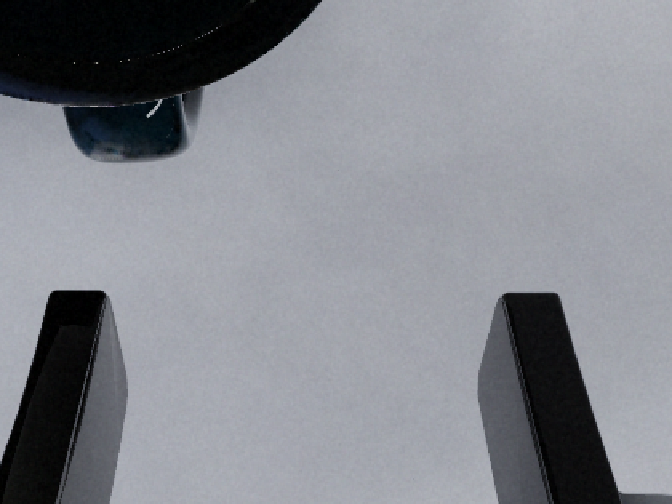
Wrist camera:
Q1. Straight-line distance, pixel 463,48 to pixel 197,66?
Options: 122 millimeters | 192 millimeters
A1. 122 millimeters

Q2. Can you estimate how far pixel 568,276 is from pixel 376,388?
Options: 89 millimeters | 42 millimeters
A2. 89 millimeters

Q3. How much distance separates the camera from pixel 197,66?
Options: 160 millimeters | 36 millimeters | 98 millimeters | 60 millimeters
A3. 160 millimeters

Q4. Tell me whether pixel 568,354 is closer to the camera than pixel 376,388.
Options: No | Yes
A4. Yes

